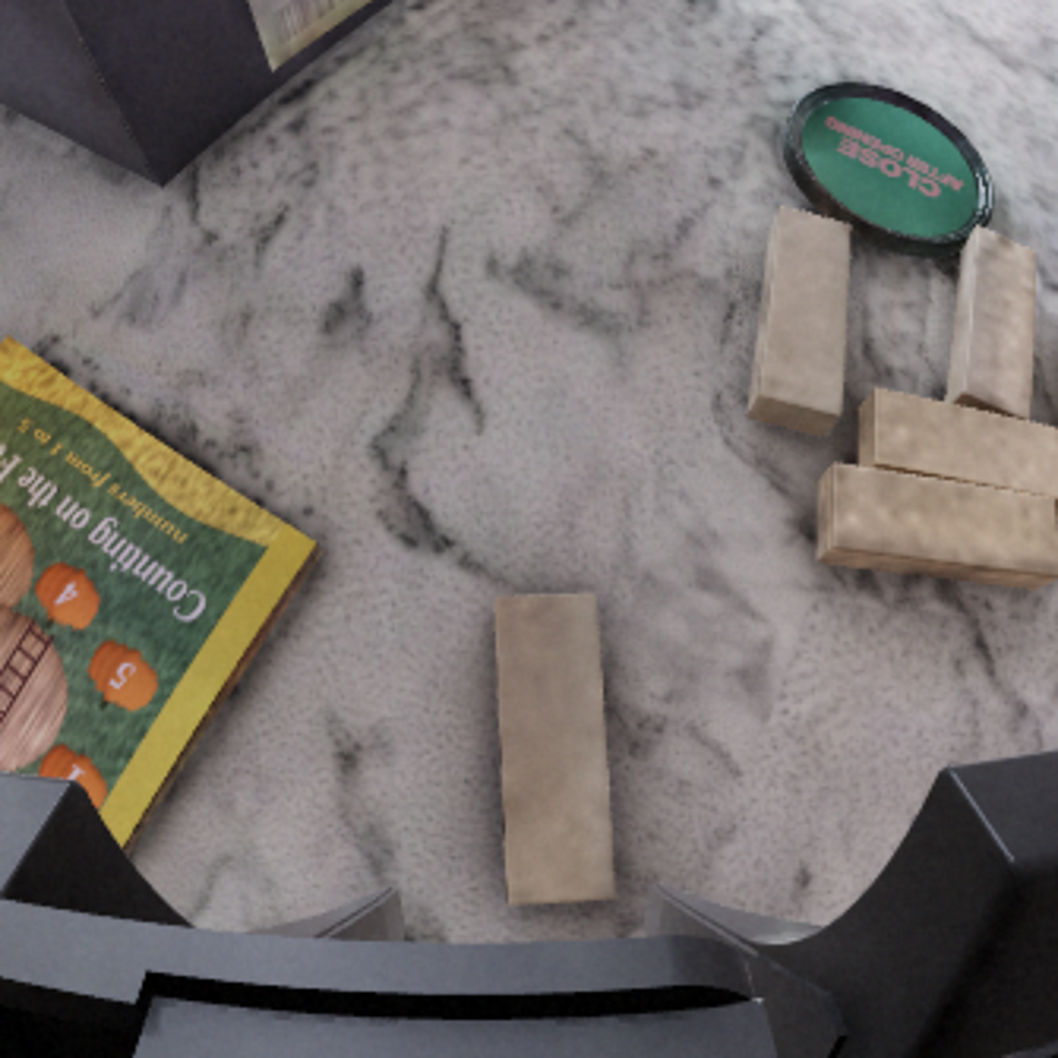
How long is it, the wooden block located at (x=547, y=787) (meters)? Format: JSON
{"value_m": 0.075}
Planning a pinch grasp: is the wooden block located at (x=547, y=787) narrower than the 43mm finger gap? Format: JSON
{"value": true}
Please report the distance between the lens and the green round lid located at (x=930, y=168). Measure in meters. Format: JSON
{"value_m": 0.284}
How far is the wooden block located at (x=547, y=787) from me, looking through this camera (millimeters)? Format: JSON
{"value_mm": 190}
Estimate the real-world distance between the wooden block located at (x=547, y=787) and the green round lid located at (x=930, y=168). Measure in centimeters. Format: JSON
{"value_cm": 26.2}
